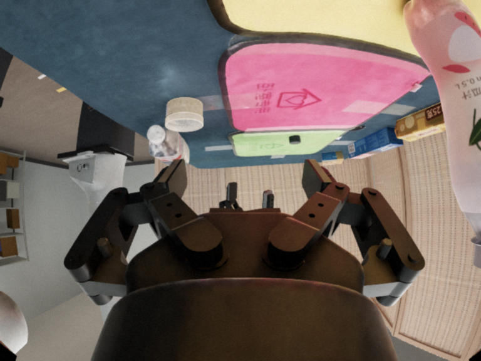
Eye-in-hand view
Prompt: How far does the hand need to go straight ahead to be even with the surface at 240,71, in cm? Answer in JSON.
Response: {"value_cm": 11.9}

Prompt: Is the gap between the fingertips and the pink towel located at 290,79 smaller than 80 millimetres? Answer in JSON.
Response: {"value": false}

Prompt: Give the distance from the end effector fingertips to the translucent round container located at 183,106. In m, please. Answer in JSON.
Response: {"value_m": 0.180}

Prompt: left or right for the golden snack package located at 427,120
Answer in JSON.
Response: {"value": "right"}

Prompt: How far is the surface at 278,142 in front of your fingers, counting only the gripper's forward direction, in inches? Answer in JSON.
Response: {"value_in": 16.2}

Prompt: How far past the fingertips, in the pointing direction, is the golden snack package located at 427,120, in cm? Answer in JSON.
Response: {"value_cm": 17.7}

